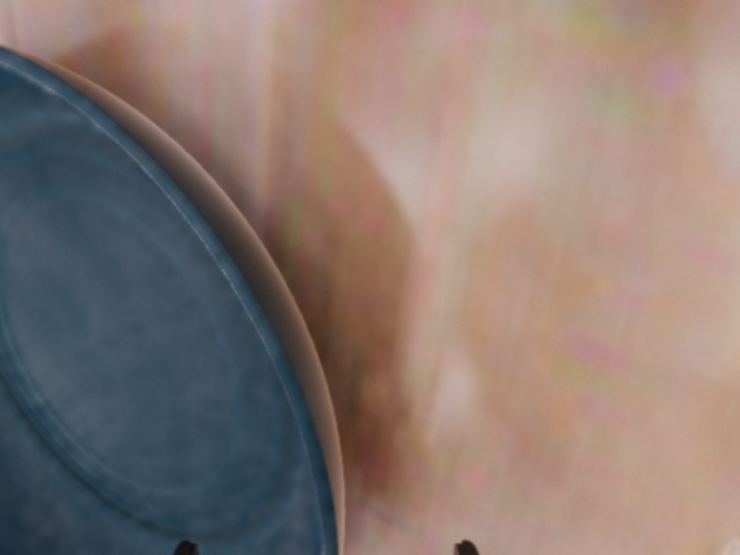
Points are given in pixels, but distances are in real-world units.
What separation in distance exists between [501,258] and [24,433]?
0.657 ft

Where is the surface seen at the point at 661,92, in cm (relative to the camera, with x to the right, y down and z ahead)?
(4.6, -3.0, 8.7)

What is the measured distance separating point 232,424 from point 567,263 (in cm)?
10.2

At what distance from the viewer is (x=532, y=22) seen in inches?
3.51

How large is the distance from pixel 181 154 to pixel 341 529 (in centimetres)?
8.1

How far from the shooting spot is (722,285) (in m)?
0.10

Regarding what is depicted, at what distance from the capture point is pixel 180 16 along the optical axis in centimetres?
11.5

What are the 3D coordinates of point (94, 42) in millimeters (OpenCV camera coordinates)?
(-72, -62, 129)

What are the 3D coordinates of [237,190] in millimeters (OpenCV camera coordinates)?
(-33, -23, 130)

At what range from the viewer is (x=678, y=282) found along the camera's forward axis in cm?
10.0

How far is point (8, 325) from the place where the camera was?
192mm

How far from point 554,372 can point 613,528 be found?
0.04m

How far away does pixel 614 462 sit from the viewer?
12.1 centimetres

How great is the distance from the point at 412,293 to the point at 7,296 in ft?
0.49

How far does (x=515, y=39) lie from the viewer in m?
0.09

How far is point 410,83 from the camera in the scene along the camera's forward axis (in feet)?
0.34

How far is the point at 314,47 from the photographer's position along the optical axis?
0.11 meters

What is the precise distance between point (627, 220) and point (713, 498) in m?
0.06
